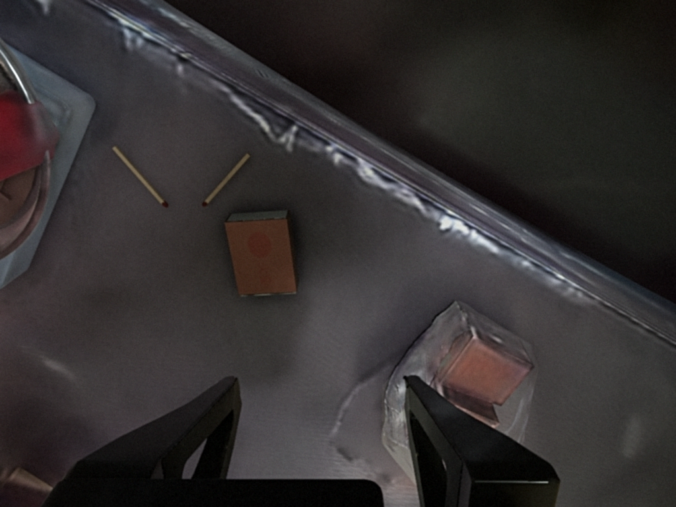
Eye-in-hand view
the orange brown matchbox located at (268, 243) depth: 26.5 centimetres
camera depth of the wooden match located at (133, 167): 26.0 centimetres
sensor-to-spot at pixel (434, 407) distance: 13.6 centimetres
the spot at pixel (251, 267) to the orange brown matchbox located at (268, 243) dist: 1.9 centimetres
